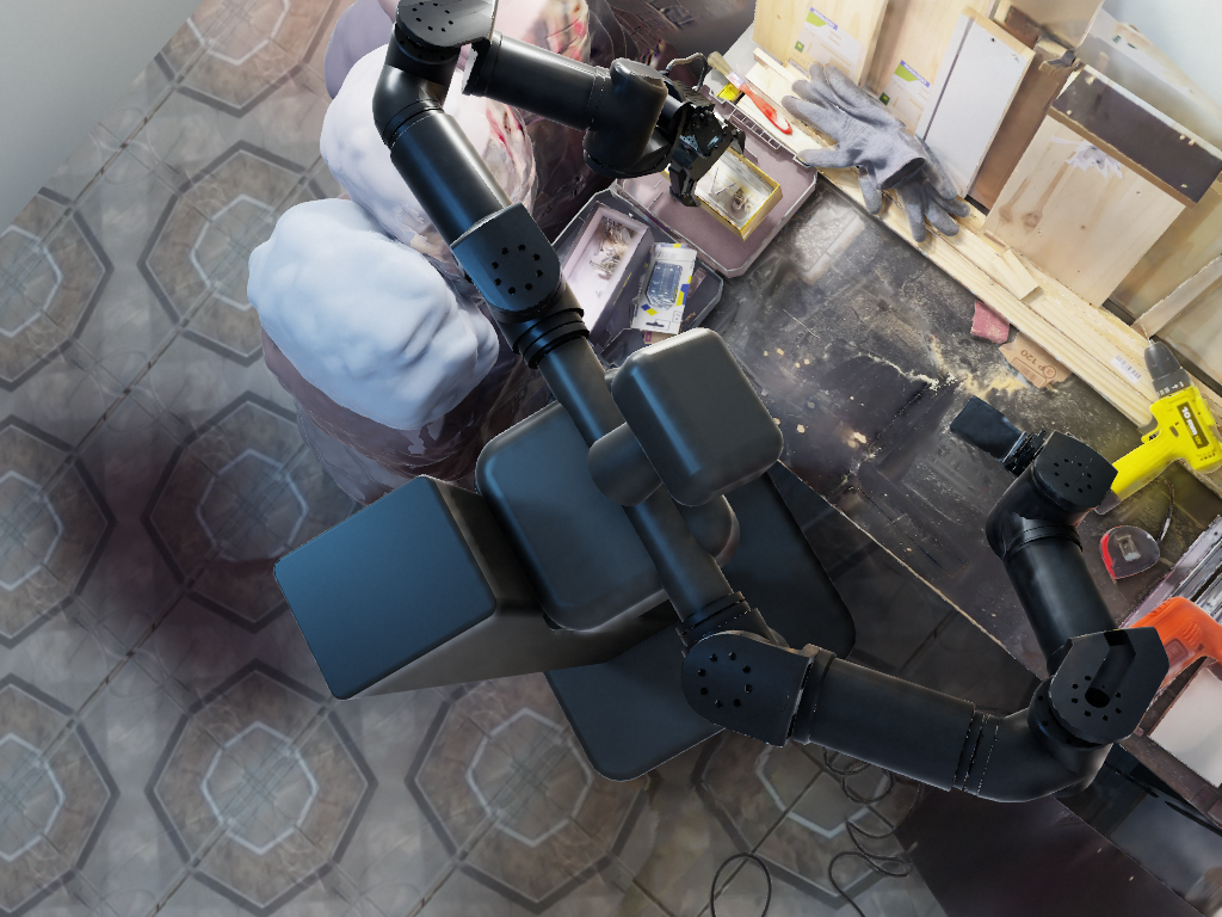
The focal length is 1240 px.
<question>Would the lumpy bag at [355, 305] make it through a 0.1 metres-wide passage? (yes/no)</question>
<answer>No</answer>
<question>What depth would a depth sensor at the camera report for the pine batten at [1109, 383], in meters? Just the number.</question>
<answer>1.66</answer>
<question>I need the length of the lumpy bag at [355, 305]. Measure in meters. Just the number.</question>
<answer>0.34</answer>
